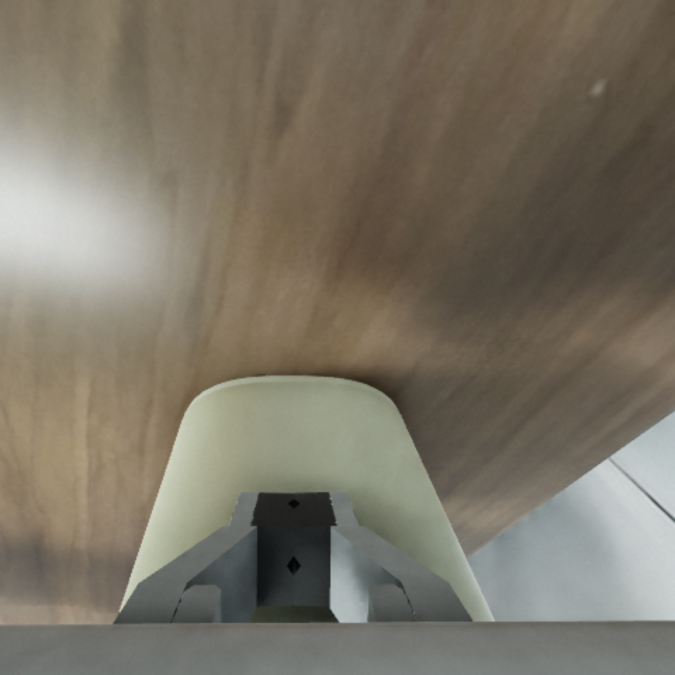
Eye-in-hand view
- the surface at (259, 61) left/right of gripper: left
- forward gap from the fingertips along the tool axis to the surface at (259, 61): 1.1 cm
